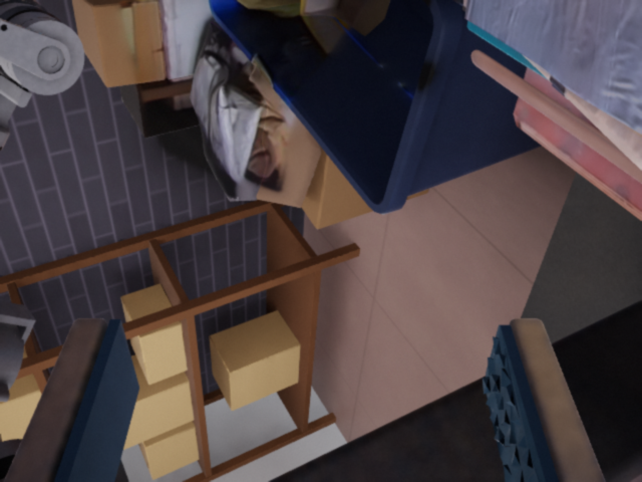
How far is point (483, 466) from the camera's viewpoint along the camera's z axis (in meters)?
0.54

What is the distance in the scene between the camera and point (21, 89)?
573mm

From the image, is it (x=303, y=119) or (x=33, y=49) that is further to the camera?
(x=303, y=119)

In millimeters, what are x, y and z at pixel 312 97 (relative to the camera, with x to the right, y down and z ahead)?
(-17, -280, 1281)

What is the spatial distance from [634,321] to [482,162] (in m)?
0.54

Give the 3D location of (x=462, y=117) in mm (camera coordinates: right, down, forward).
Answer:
(222, -192, 1024)

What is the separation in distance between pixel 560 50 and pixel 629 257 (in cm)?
52.9

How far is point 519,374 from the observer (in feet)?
0.37

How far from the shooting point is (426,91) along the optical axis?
0.91 meters

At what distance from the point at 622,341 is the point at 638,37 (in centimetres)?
37.7

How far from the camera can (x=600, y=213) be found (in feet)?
2.90

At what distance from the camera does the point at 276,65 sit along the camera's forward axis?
4.409ft

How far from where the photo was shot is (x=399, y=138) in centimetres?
122.3

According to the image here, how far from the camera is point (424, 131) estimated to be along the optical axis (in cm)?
96.6

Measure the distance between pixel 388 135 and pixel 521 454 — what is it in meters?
1.15

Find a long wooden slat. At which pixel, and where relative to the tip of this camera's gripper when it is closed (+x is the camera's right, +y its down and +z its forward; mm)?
(587, 131), offset (194, -101, 343)

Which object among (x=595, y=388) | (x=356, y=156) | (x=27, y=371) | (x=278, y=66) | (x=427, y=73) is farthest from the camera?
(x=27, y=371)

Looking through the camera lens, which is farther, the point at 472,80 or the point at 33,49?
the point at 472,80
